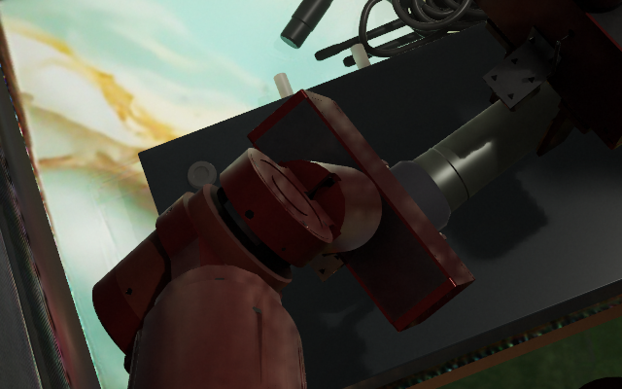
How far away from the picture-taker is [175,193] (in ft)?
3.23

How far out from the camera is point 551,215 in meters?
0.95

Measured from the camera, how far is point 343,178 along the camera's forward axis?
0.66 meters

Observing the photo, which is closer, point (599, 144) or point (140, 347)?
point (140, 347)

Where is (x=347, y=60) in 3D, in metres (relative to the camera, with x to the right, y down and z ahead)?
(0.029, -0.105, 1.046)

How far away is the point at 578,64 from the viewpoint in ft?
2.60

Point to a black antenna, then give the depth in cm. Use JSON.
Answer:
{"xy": [346, 45], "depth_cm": 105.1}

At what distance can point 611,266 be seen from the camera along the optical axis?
3.066 feet

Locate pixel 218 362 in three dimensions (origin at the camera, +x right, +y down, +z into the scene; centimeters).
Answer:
(-3.1, 5.6, 44.5)

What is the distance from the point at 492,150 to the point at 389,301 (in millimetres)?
180

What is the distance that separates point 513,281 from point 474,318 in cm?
3.8

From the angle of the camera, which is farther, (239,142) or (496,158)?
(239,142)

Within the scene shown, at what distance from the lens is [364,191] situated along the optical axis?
68.8 cm

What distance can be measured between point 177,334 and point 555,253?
0.52 meters

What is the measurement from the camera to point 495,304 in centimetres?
93.4

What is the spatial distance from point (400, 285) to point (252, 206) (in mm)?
178

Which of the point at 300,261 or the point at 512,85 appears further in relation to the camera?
the point at 512,85

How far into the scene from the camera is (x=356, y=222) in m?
0.67
